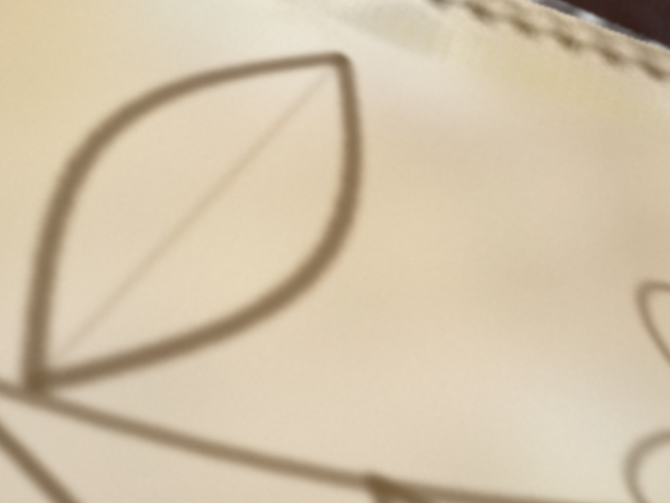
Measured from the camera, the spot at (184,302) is 14cm away.
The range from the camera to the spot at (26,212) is 14cm.
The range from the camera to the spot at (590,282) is 17cm.
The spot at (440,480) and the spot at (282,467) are 2cm apart.
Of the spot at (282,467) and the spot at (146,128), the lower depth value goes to the spot at (282,467).
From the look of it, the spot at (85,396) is 13cm from the camera.
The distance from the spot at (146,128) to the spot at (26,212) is 2cm.
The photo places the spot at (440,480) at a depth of 14cm.
